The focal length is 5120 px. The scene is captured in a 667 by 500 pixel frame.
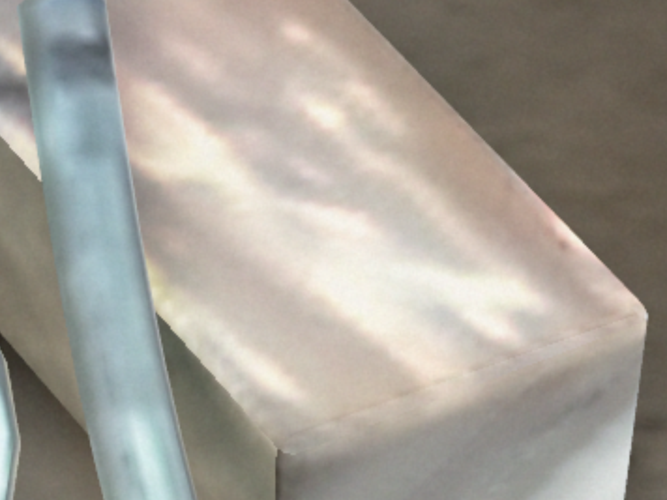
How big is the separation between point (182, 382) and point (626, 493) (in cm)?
6.1

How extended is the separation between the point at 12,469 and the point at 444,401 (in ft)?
0.149

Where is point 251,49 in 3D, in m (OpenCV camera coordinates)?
(-0.009, -0.021, 0.547)

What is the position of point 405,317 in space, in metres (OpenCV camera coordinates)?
(0.007, 0.007, 0.528)

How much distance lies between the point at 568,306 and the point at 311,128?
0.114 feet

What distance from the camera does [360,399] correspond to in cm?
52.2

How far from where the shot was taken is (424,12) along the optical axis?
1.982 feet

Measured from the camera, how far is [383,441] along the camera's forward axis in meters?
0.524

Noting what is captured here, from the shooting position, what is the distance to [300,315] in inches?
20.77

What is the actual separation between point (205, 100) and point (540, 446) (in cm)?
5.1

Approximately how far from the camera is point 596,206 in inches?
23.18

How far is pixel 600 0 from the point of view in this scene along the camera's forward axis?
0.606 m

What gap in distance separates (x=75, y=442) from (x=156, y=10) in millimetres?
52

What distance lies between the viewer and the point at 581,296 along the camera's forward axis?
20.86 inches

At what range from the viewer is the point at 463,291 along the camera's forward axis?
0.530m

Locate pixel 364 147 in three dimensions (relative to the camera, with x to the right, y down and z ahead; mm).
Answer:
(3, -11, 540)

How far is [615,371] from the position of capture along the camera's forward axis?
1.754 feet
